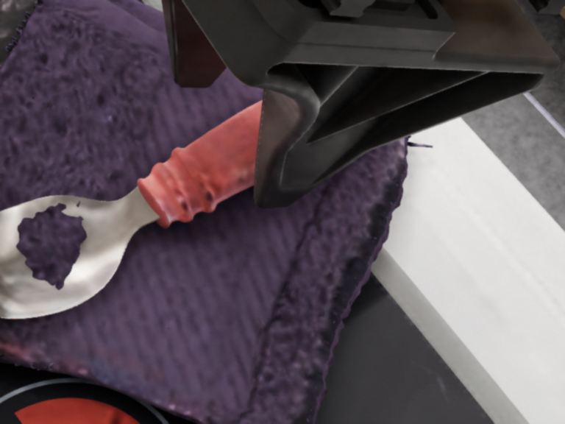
How far does the spoon at (x=213, y=157) lie from the point of view of this shot? Answer: The spoon at (x=213, y=157) is at a depth of 14.9 inches.
In this picture, how far from the camera is point (x=179, y=98)? Answer: The estimated depth of point (x=179, y=98) from the camera is 15.7 inches.
Depth to point (x=137, y=360), please. Answer: In this image, the depth of point (x=137, y=360) is roughly 14.4 inches.
Checking: how far is point (x=121, y=112) from my camera right now? Answer: From the viewpoint of this photo, point (x=121, y=112) is 15.4 inches away.
What's the camera depth reading for point (x=463, y=90)? Answer: The depth at point (x=463, y=90) is 13.1 inches.
In three-dimensional space, how far apart are point (x=121, y=112) and the spoon at (x=213, y=157)? Answer: The 3D distance between point (x=121, y=112) and the spoon at (x=213, y=157) comes to 1.2 inches.
